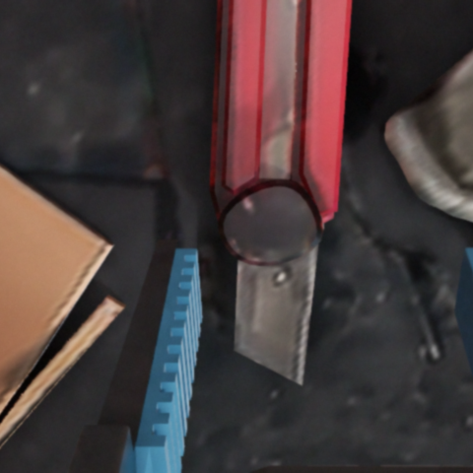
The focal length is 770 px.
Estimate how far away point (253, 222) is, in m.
0.205
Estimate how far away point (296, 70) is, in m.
0.201
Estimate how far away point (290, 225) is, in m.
0.205
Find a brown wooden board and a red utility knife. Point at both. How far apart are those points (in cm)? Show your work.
Brown wooden board: pixel (1, 245), depth ≈ 22.2 cm
Red utility knife: pixel (281, 167), depth ≈ 20.5 cm
Offset across the image ≈ 8.4 cm
Depth offset = 22.2 - 20.5 = 1.7 cm
Straight-line distance = √(offset across the image² + depth offset²) = √(8.4² + 1.7²) = 8.6 cm
